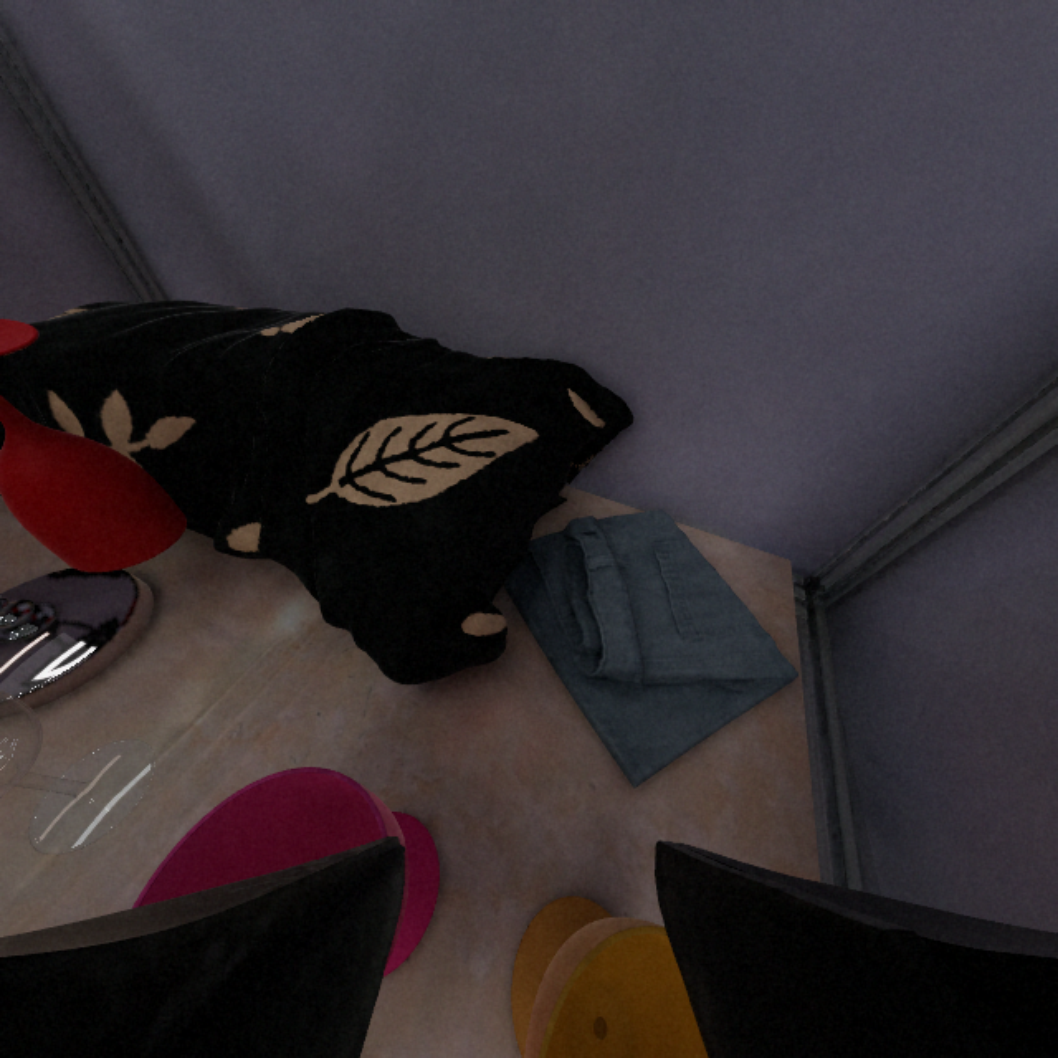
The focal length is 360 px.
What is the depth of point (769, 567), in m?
0.454
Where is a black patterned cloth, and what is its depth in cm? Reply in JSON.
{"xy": [410, 455], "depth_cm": 29.7}
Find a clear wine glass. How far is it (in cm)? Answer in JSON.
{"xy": [65, 815], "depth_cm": 24.6}
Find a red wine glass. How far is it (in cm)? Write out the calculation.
Pixel: (81, 521)
Opposite edges: (49, 549), (102, 444)
Span in the image = √((102 − 49)² + (549 − 444)²) = 118 px
True span ≈ 8.9 cm
Depth = focal length × true span ÷ span in the image = 360 × 8.9 ÷ 118 = 27.2 cm
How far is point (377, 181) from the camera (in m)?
0.385
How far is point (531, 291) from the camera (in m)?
0.394
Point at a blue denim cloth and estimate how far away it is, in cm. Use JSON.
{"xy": [638, 633], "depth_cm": 35.6}
